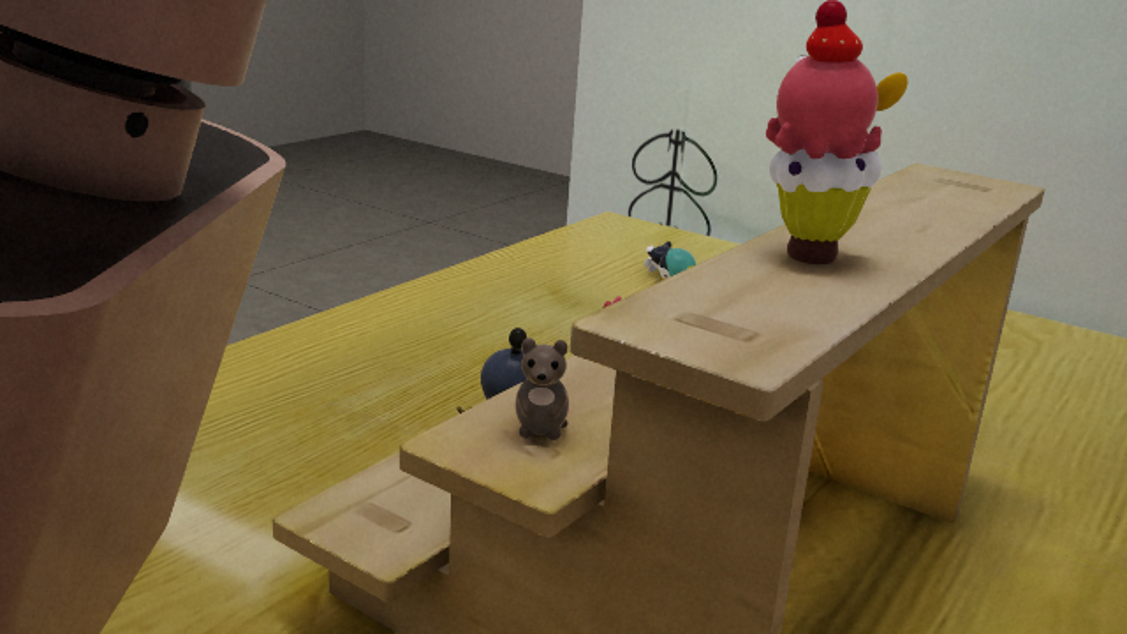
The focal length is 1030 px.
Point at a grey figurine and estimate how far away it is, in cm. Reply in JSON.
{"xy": [537, 409], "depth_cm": 34.1}
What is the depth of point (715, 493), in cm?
30.0
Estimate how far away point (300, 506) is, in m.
0.405
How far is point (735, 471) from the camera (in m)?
0.294
